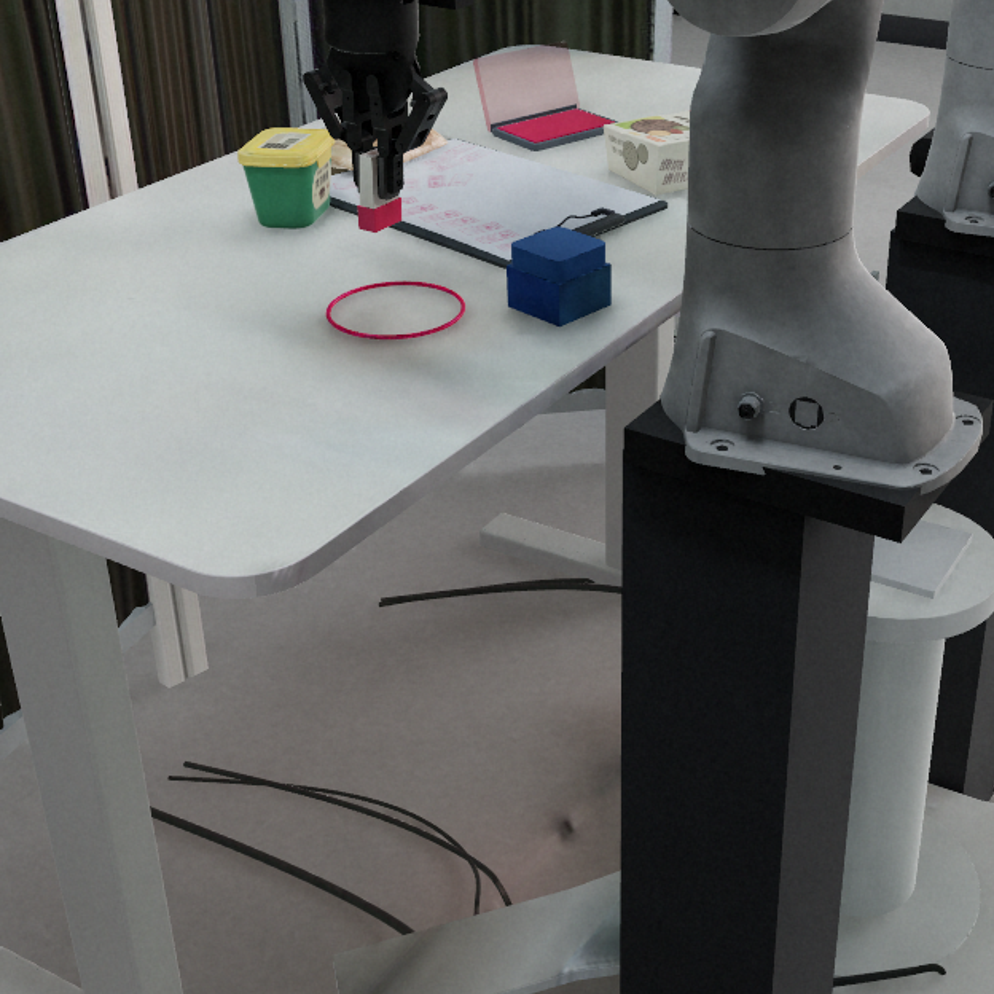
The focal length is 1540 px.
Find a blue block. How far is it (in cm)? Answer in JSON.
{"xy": [564, 276], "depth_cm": 124.6}
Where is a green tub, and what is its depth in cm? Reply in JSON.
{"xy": [293, 193], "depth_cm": 143.5}
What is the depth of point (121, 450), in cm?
107.5
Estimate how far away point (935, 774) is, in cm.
169.5
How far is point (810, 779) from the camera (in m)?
1.175
